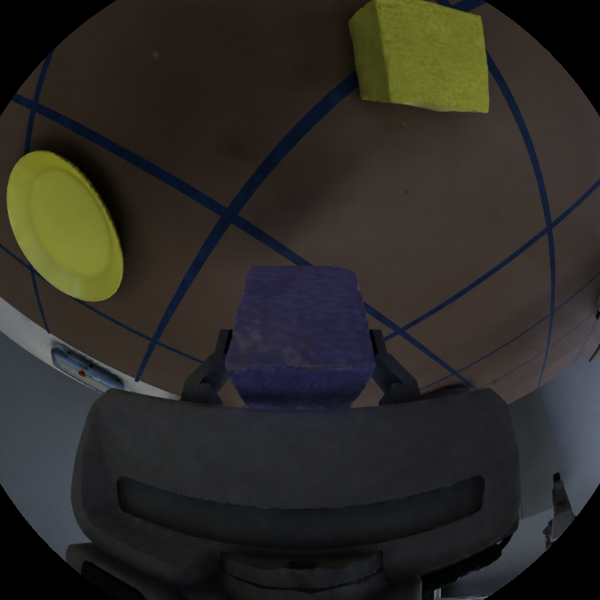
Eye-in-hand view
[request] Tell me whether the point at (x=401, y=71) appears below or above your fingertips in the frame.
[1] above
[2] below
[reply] 1
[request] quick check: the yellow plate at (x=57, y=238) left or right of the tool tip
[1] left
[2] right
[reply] 1
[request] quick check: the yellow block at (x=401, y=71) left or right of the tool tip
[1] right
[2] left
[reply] 1
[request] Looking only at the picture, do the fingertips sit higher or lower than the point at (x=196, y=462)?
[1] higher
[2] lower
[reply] 1
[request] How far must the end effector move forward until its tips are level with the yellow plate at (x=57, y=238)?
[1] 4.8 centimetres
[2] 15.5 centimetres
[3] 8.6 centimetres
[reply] 3
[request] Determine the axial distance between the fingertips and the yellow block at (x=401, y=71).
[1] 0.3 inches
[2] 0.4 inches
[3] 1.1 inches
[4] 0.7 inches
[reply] 3
